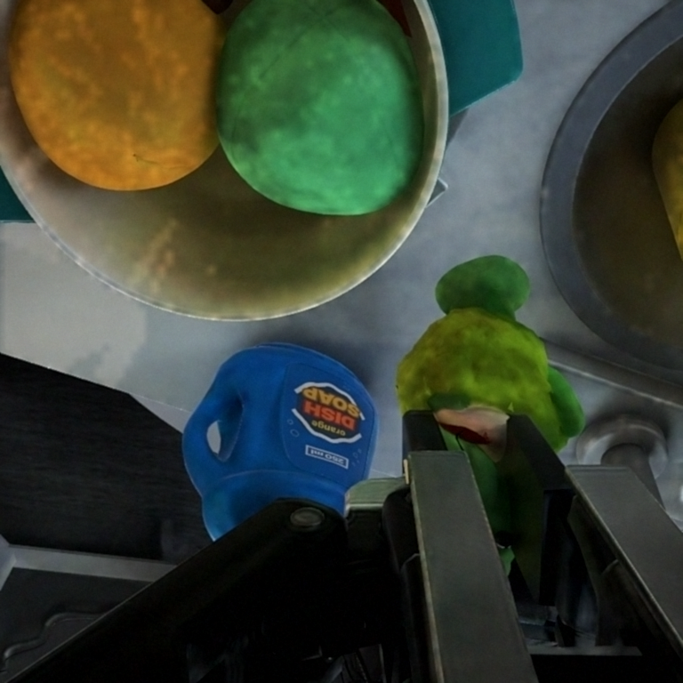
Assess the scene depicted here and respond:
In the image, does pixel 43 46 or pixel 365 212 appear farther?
pixel 365 212

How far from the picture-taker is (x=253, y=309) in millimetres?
241

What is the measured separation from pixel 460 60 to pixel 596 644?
0.476 ft

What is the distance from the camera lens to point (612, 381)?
0.330 metres

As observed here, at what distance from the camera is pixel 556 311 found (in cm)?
33.1

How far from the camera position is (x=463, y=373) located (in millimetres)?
168

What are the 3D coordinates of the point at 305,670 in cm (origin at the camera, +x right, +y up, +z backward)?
(-0.5, -5.0, -12.0)

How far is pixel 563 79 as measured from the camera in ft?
0.916

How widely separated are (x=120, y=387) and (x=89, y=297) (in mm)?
48

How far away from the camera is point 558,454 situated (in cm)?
35.3

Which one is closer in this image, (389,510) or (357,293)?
(389,510)

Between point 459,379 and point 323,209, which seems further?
point 323,209

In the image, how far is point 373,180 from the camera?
21.5 centimetres

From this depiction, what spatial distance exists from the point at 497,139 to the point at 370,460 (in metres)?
0.132

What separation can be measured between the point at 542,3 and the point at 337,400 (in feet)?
0.535

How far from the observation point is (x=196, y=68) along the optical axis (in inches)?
8.17

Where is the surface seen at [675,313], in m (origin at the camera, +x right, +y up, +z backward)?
(0.147, 0.012, -0.351)
